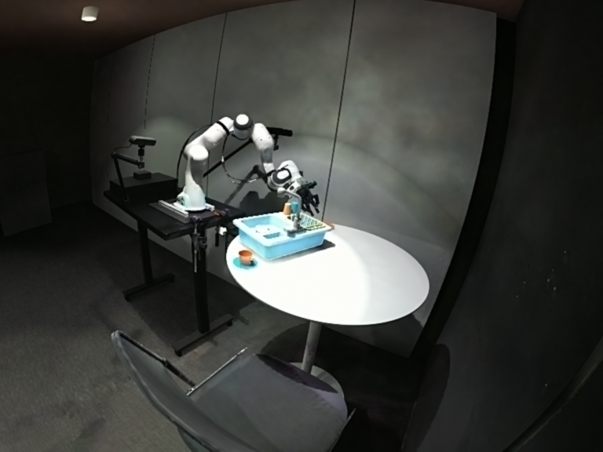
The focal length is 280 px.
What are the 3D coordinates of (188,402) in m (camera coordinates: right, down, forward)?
(-0.264, 0.412, 0.525)

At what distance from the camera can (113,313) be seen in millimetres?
1956

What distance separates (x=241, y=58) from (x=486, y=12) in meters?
1.908

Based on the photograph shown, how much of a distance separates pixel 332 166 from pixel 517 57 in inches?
57.79

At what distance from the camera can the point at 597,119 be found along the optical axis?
1.142 feet

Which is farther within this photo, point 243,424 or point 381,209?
point 381,209

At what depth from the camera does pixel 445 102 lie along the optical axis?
1447 millimetres

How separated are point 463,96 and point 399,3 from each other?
2.518 feet

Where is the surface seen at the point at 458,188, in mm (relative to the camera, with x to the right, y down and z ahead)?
(988, -234, 1551)

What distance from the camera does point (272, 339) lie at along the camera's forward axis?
2.091 metres

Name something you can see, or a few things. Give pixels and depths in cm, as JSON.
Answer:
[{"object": "chair", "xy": [232, 408], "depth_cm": 74.4}, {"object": "blue toy sink", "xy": [250, 223], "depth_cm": 129.3}, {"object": "grey faucet", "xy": [296, 227], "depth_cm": 120.2}]

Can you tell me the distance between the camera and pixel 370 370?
1868mm

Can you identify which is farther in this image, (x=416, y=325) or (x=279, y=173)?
(x=416, y=325)

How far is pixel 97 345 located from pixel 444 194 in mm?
2695

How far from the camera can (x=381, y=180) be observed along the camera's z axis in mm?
1786

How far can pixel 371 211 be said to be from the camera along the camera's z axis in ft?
6.143

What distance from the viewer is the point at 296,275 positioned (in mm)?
1052

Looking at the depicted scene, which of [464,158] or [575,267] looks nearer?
[575,267]
